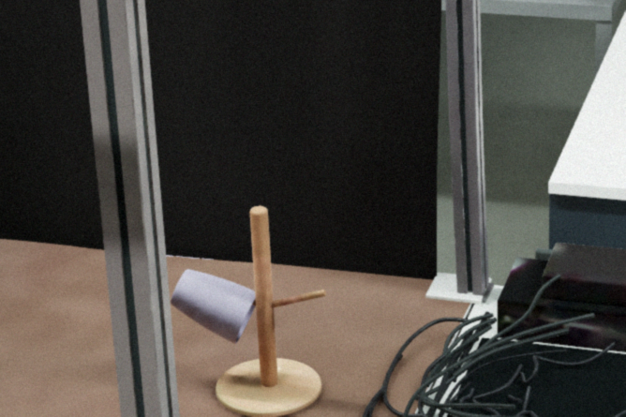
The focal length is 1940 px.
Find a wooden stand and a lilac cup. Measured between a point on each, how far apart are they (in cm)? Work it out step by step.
Wooden stand: pixel (278, 378), depth ~ 270.8 cm
Lilac cup: pixel (216, 307), depth ~ 263.3 cm
Difference in the image plane ~ 13.4 cm
Depth difference = 270.8 - 263.3 = 7.5 cm
Total distance = sqrt(difference in the image plane**2 + depth difference**2) = sqrt(13.4**2 + 7.5**2) = 15.4 cm
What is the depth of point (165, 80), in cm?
296.5
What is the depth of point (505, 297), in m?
2.78
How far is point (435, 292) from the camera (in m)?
2.92
